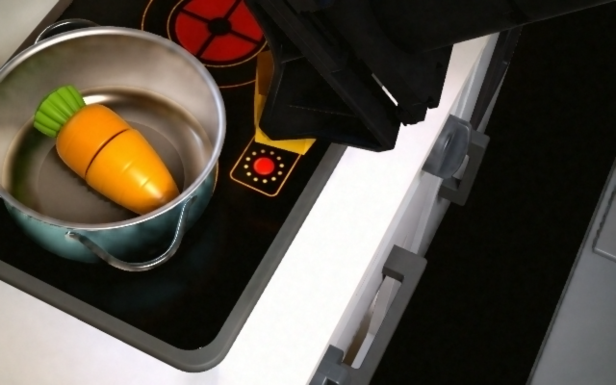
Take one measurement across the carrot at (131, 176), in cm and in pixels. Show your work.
Actual span ≈ 3.3 cm
Edge pixels: (107, 197), (157, 156)
Apparent span = √((157 − 107)² + (197 − 156)²) = 65 px
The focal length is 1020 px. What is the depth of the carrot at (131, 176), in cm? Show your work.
Distance from the camera = focal length × actual span / apparent span = 1020 × 3.3 / 65 = 51.8 cm
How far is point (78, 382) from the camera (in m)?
0.486
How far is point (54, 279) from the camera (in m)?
0.510
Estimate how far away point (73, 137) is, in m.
0.511
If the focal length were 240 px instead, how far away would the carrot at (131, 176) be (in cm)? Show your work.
Distance from the camera = focal length × actual span / apparent span = 240 × 3.3 / 65 = 12.2 cm
